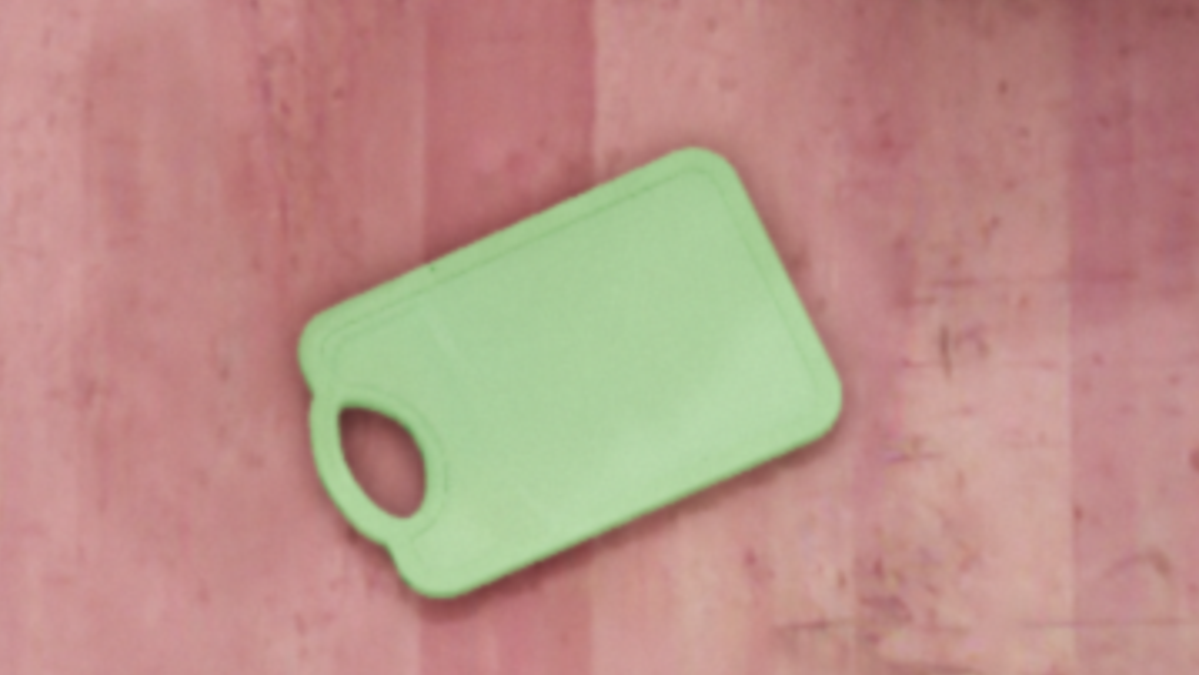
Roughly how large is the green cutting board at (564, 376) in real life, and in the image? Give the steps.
Physical span ~ 14.0 cm
Opposite edges: (323, 486), (787, 276)
Apparent span = sqrt((787 - 323)**2 + (486 - 276)**2) = 509 px
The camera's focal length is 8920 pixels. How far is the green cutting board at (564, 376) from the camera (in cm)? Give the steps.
Distance from the camera = focal length * physical span / apparent span = 8920 * 14.0 / 509 = 245.3 cm
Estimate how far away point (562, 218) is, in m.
2.452
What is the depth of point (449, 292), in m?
2.446
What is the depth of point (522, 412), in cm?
243.7
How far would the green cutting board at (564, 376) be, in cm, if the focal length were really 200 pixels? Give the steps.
Distance from the camera = focal length * physical span / apparent span = 200 * 14.0 / 509 = 5.5 cm
